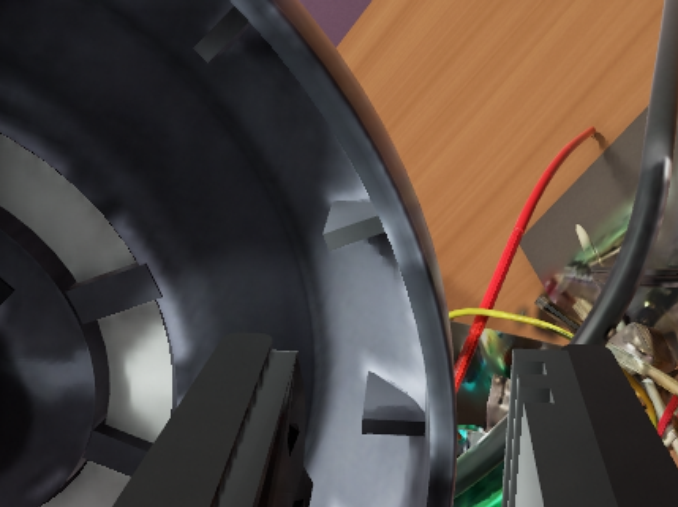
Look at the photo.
**Is the target, the spot at pixel x=516, y=275, left or right of where the fingers are? Format: JSON**
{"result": "right"}

**Would the jaws have to travel up or down in the wrist-cam image to be aimed directly at the spot at pixel x=174, y=195? Format: JSON**
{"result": "up"}

**Tell me whether the spot at pixel x=174, y=195 is left or right of the end effector. Format: JSON**
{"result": "left"}

